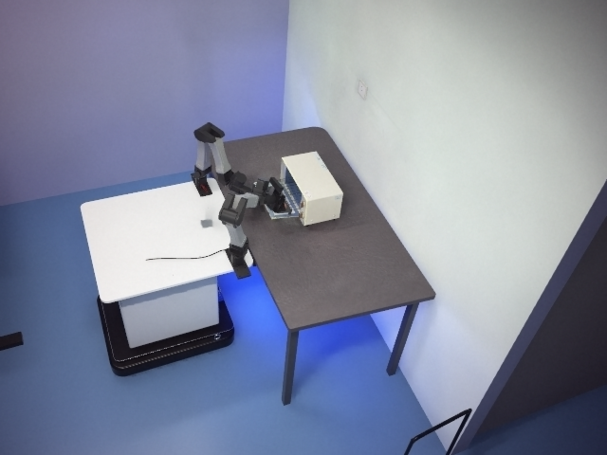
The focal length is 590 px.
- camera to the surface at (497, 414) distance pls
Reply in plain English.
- Its depth is about 9.9 ft.
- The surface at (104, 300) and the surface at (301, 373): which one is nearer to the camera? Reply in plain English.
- The surface at (104, 300) is nearer.
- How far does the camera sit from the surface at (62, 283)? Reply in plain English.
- Somewhere near 11.9 ft.
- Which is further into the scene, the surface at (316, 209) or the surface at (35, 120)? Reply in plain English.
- The surface at (35, 120) is farther.
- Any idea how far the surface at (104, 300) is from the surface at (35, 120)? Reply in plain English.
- Roughly 5.6 ft in a straight line.
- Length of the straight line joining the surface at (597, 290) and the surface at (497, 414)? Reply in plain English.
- Somewhere around 3.1 ft.
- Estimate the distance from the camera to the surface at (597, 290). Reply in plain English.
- Maybe 7.9 ft.
